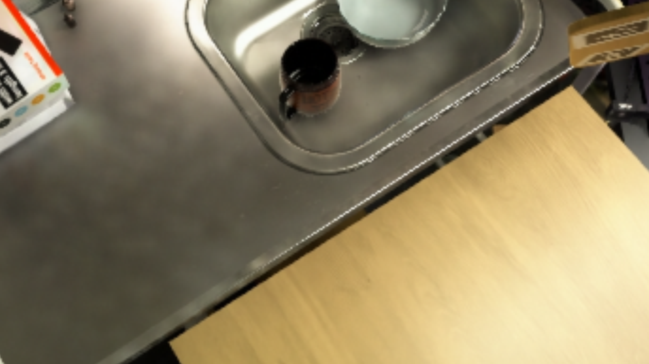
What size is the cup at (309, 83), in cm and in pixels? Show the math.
Actual size ≈ 12.3 cm
Edge pixels: (309, 38), (309, 116)
Size in the image = 116 - 38 = 78 px
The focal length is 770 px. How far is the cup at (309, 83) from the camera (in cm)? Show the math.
Depth = focal length × actual size / size in the image = 770 × 12.3 / 78 = 121.4 cm
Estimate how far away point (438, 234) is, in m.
1.01
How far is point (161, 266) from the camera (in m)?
1.03
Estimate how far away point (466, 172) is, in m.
1.03
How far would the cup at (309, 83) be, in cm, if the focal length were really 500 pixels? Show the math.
Depth = focal length × actual size / size in the image = 500 × 12.3 / 78 = 78.8 cm
